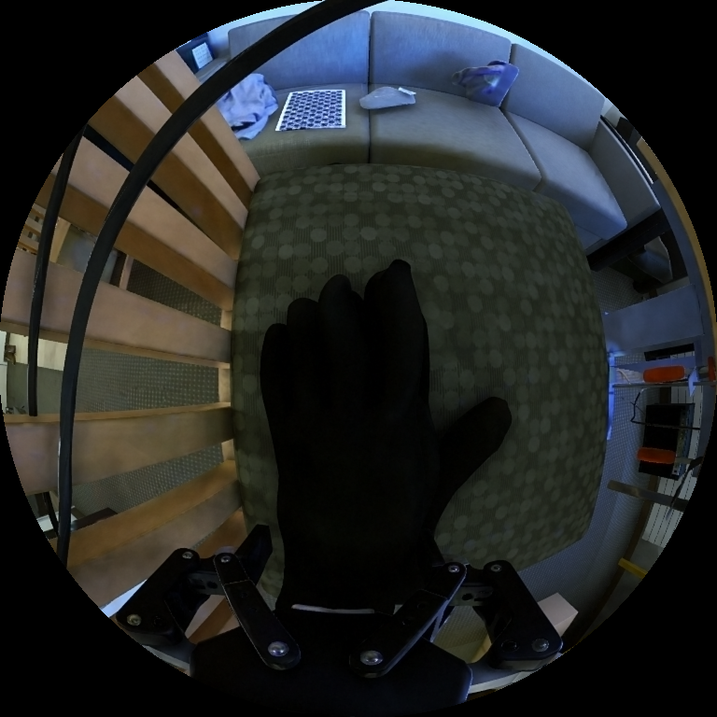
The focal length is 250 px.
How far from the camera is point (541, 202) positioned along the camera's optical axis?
20.3 centimetres

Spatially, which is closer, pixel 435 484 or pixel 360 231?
pixel 435 484

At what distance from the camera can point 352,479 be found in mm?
109

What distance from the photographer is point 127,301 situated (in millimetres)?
83

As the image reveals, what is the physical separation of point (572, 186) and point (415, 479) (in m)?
1.073

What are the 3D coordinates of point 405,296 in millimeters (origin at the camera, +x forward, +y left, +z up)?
(122, -24, 32)

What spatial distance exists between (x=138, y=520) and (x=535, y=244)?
0.389 meters

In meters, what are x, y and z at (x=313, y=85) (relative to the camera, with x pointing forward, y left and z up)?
(0.538, 0.179, 1.082)

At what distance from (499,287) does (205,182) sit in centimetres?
25.2

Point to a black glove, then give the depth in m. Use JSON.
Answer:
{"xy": [356, 374], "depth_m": 0.117}

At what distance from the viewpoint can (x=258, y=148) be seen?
19.43 inches

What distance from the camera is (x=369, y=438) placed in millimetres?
111

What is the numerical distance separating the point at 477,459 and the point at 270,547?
0.470 feet

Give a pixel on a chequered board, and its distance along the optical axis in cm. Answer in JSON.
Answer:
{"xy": [332, 114], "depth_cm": 49.8}

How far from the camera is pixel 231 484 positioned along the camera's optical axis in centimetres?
16.5

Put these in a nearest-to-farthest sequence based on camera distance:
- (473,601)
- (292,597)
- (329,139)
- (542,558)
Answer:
(473,601), (292,597), (542,558), (329,139)

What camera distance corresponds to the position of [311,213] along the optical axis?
0.622 feet

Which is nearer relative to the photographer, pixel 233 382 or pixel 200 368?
pixel 233 382

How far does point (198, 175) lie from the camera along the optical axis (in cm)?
11.8
